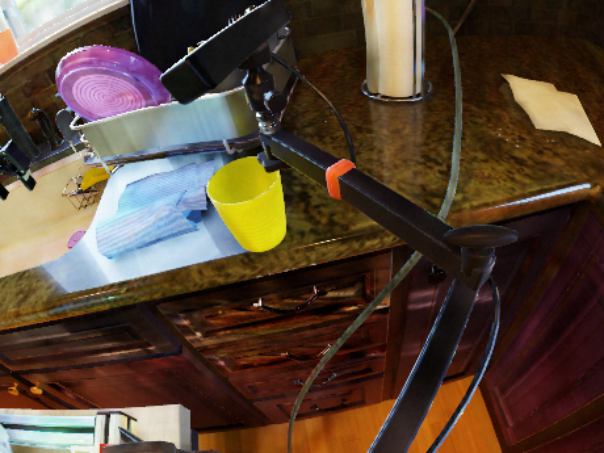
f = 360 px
> How far from the camera would you say the paper towel roll at (391, 7) is? Give it in cm. Use a full sentence.
In camera coordinates, the paper towel roll at (391, 7) has a depth of 46.6 cm.
> What's the distance from my viewpoint to the cream napkin at (541, 113)? Give it in cm. Use a full sentence.
From the look of it, the cream napkin at (541, 113) is 48.7 cm from the camera.
> What's the depth to the purple dish at (89, 76)? Give it in cm. Use a full sentence.
The distance between the lens and the purple dish at (89, 76) is 38.7 cm.
> Which of the dish rack at (234, 128) and the yellow cup at (231, 184) is at the front, depth-wise? Use a full sentence.
Weighing the dish rack at (234, 128) against the yellow cup at (231, 184) for camera distance, the nearer is the yellow cup.
